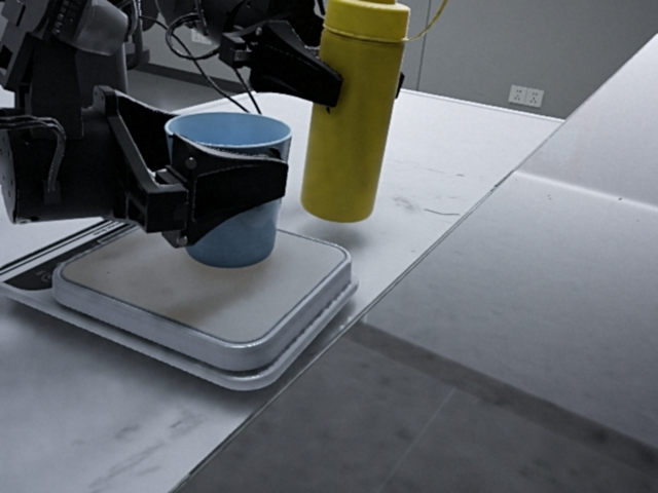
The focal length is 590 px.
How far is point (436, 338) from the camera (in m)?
0.216
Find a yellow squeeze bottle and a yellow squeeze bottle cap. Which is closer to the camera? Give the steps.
Yellow squeeze bottle: pixel (353, 175), depth ≈ 45.1 cm
Yellow squeeze bottle cap: pixel (395, 25), depth ≈ 40.5 cm
Comparison: 40.5 < 45.1
Closer to the camera: yellow squeeze bottle cap
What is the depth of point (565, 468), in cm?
16.4
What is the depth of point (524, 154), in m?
0.773
